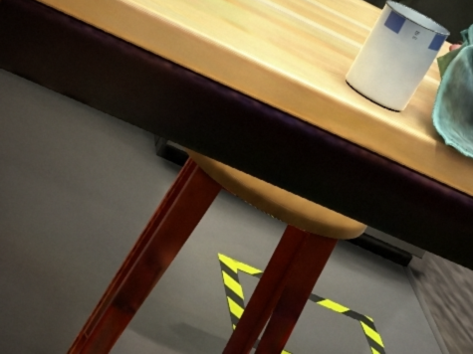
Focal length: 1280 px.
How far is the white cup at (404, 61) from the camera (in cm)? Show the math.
Actual span ≈ 7.0 cm
Edge pixels: (365, 40), (426, 73)
Span in the image = √((426 - 365)² + (73 - 40)²) = 69 px
Distance from the camera = focal length · actual span / span in the image = 1280 · 7.0 / 69 = 129.9 cm
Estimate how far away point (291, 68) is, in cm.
125.9
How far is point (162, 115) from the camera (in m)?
1.252
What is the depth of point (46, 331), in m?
2.594
